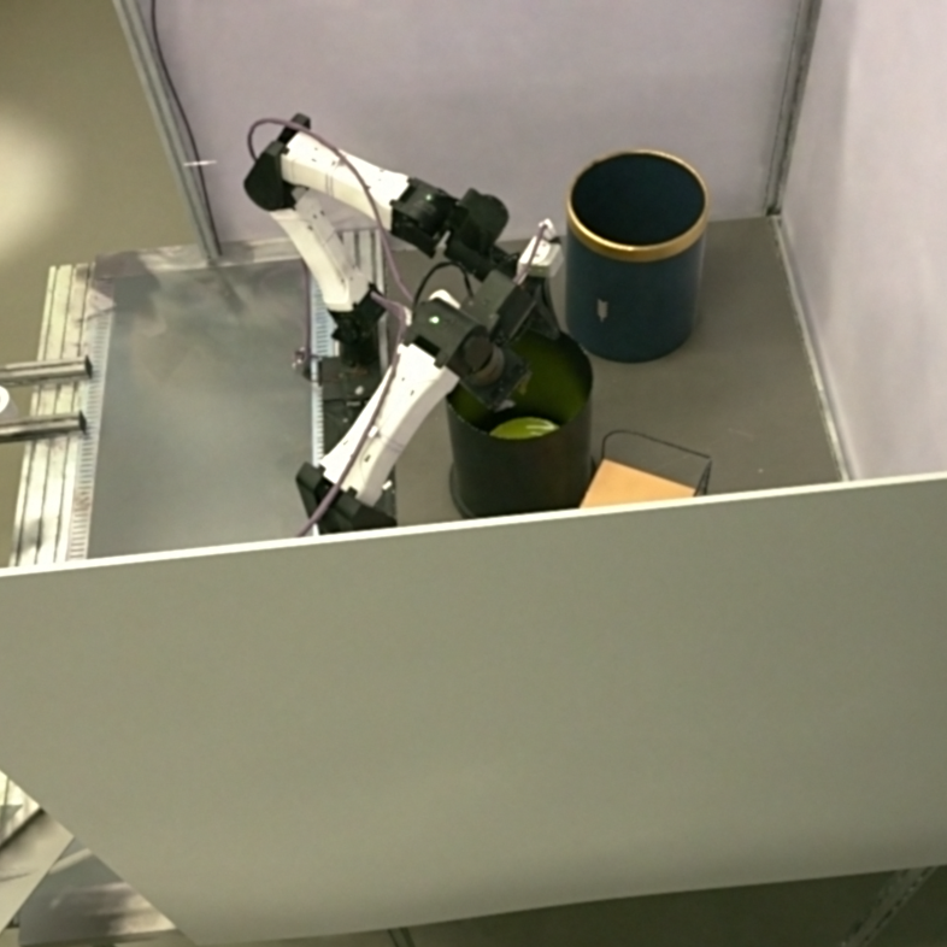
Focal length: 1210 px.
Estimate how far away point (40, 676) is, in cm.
94.1
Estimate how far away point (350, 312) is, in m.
1.93
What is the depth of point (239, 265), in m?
2.22
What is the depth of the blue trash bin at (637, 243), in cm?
193.4
